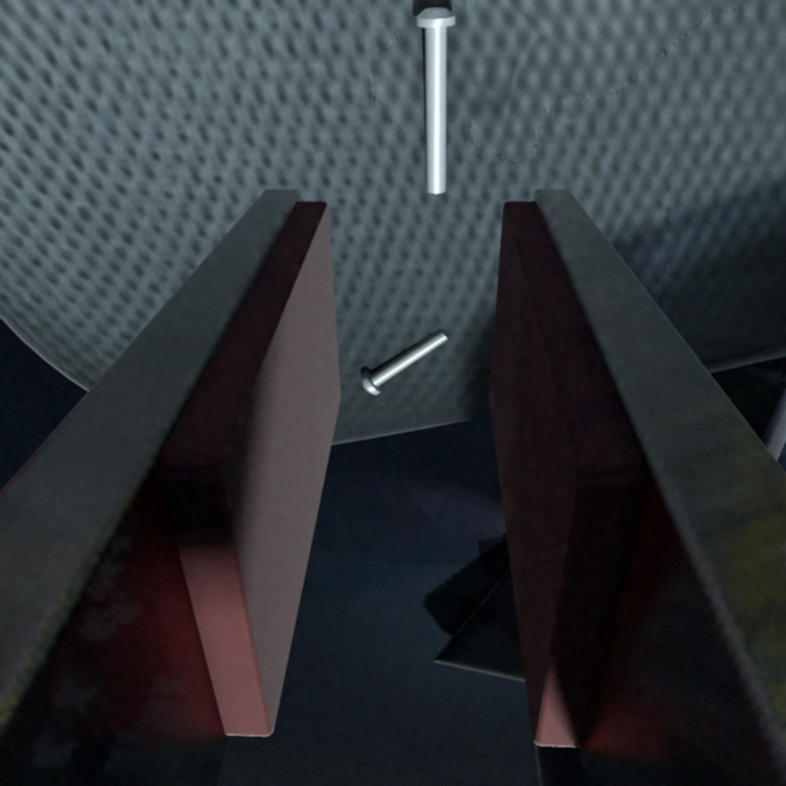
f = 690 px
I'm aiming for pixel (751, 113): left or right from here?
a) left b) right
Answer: b
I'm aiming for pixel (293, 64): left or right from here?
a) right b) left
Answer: b
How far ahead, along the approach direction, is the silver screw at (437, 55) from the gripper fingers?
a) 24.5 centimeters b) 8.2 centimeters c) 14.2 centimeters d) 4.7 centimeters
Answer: b
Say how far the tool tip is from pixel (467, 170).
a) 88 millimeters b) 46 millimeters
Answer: a
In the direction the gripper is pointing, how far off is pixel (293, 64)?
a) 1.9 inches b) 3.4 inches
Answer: b
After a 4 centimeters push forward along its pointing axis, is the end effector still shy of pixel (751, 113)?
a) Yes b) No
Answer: a
